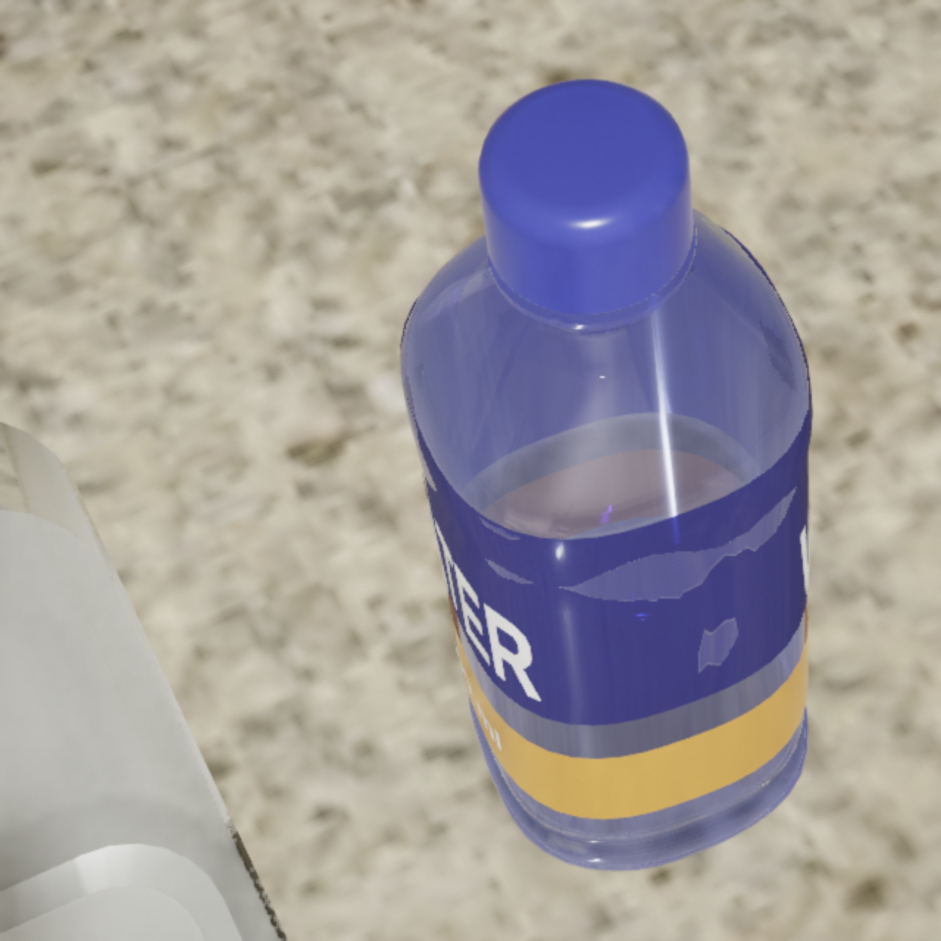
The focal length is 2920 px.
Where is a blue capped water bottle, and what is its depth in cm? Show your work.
Position in the image: (599, 503)
Edge pixels: (444, 573), (809, 506)
Size in the image = sqrt((809 - 444)^2 + (573 - 506)^2) = 371 px
Physical size ≈ 6.2 cm
Depth = focal length * physical size / size in the image = 2920 * 6.2 / 371 = 48.8 cm
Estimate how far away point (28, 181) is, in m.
0.665
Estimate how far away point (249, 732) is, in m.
0.579
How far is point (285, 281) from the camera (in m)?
0.641
